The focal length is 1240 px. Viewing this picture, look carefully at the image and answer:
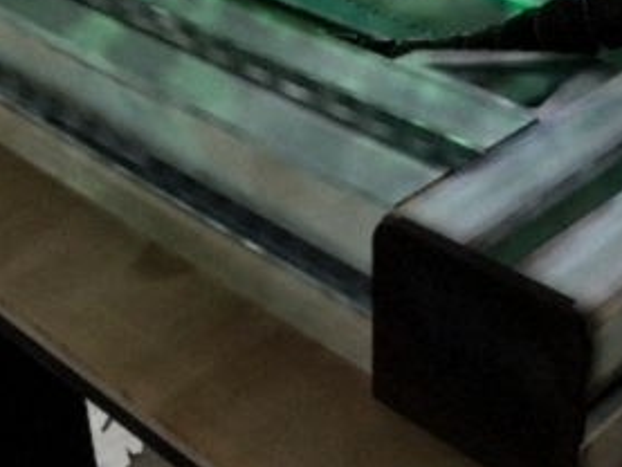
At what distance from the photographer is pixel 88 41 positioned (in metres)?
0.250

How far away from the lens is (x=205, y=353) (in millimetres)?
225

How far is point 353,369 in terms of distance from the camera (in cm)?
22.0

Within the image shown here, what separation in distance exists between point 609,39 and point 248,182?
0.074m

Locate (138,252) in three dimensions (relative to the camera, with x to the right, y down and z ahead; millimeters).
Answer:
(-35, 4, 252)

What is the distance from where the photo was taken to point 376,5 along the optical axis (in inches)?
11.51

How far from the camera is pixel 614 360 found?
0.181 metres

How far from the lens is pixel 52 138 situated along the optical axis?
0.887 feet

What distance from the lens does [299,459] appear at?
0.203 metres

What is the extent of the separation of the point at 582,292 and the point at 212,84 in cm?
8.8

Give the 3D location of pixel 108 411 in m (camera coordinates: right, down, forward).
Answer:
(-0.046, 0.040, 0.282)

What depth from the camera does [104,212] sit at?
0.265 meters

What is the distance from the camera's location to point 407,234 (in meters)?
0.189

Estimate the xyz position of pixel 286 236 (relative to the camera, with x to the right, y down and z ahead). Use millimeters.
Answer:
(-5, 1, 235)
